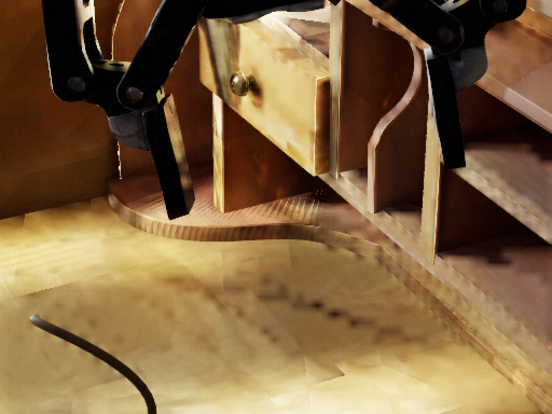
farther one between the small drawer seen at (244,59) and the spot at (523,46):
the small drawer seen at (244,59)
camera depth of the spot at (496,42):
86.0 centimetres
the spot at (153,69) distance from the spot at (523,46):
41.0 centimetres
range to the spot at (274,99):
121.4 centimetres
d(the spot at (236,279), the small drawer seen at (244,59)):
20.9 centimetres
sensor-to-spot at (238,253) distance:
138.0 centimetres
